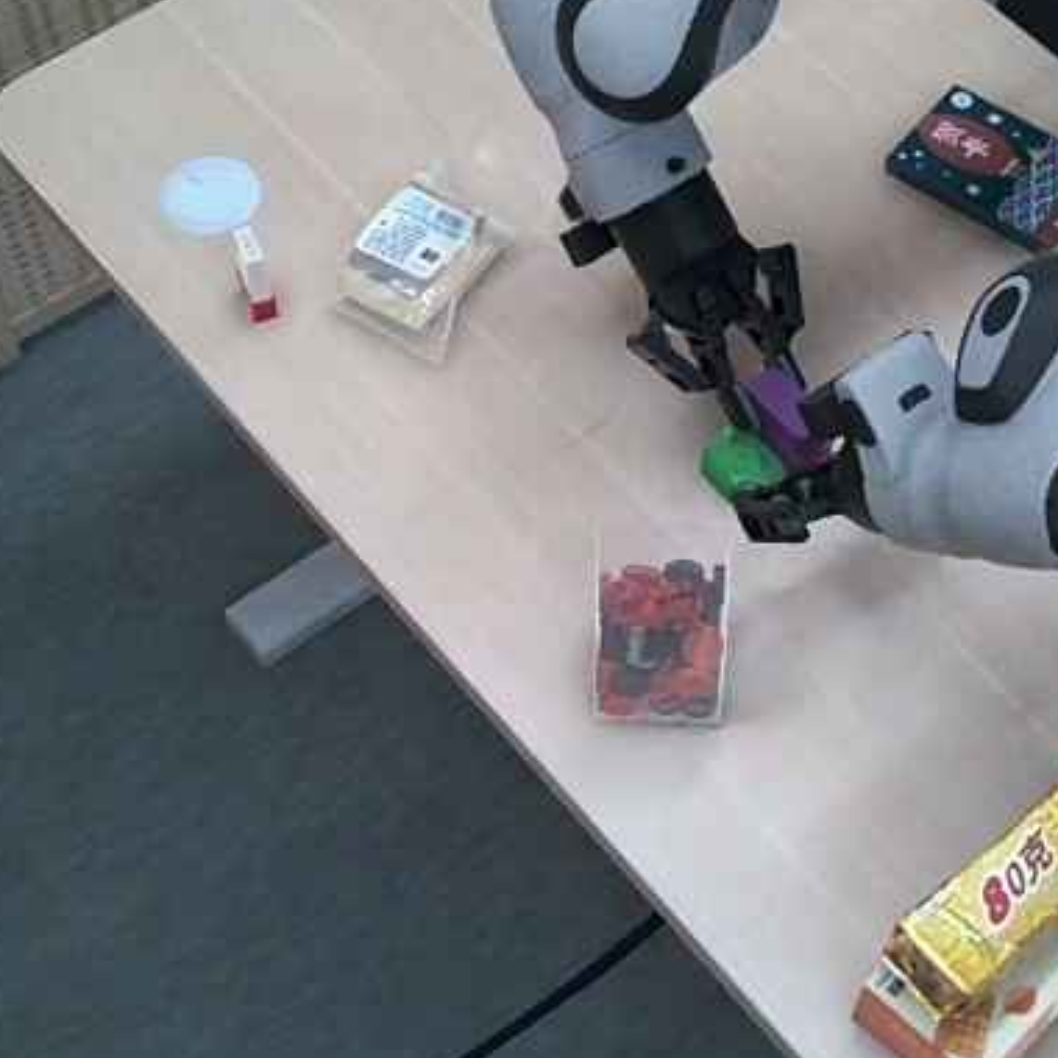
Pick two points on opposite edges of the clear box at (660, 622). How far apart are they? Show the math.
Real size ≈ 7.9 cm
Edges: (596, 622), (725, 622)
Size in the image = 725 - 596 = 129 px
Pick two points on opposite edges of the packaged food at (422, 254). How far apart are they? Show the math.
Real size ≈ 11.7 cm
Edges: (376, 330), (458, 198)
Size in the image = √((458 - 376)² + (330 - 198)²) = 155 px
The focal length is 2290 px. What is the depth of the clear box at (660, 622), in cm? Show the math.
Distance = focal length · real size / size in the image = 2290 · 7.9 / 129 = 140.2 cm
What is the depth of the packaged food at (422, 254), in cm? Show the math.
Distance = focal length · real size / size in the image = 2290 · 11.7 / 155 = 172.9 cm
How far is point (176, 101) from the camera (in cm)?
178.7
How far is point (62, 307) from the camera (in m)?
2.55
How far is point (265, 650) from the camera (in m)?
2.32
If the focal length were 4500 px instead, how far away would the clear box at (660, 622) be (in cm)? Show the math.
Distance = focal length · real size / size in the image = 4500 · 7.9 / 129 = 275.6 cm
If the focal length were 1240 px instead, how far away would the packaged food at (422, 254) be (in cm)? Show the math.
Distance = focal length · real size / size in the image = 1240 · 11.7 / 155 = 93.6 cm
